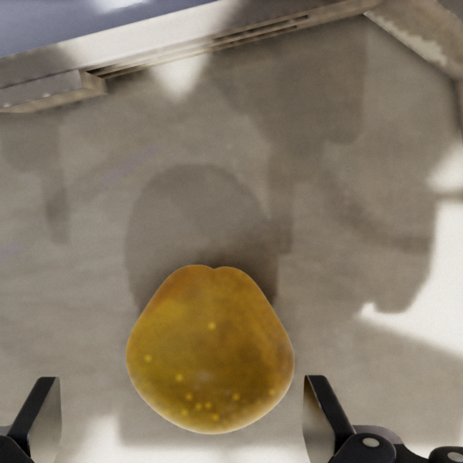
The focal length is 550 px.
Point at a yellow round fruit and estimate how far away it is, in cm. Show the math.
Pixel: (214, 383)
Edges: (161, 284), (253, 422)
Span in pixels = sqrt((253 - 161)^2 + (422 - 284)^2) = 166 px
True span ≈ 5.7 cm
Distance = focal length * true span / span in pixels = 550 * 5.7 / 166 = 18.9 cm
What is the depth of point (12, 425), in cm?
15.0
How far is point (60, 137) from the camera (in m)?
0.215
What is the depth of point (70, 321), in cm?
23.0
